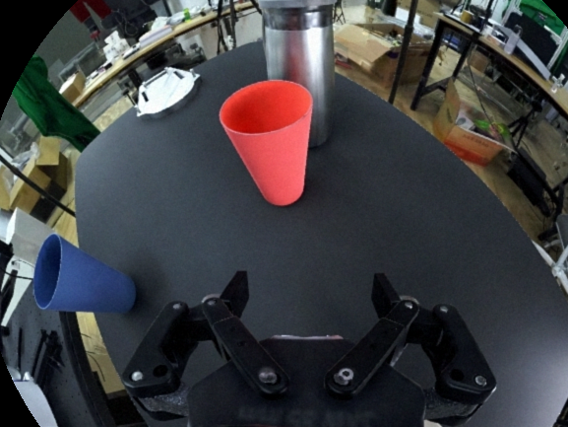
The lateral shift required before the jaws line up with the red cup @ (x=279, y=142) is 2.7 centimeters to the left.
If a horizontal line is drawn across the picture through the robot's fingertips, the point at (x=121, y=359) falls below it.
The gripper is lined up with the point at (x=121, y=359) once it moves 28.8 centimeters to the left and 17.2 centimeters down.
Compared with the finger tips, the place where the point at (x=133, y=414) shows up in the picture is lower.
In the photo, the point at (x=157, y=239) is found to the left of the gripper.
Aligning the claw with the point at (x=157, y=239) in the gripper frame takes 23.3 centimeters to the left and 1.8 centimeters down.
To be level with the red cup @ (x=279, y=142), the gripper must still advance 5.1 centimeters.
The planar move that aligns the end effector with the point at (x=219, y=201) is 13.5 centimeters to the left and 2.8 centimeters up.
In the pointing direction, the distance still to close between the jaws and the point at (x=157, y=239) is 13.3 centimeters.
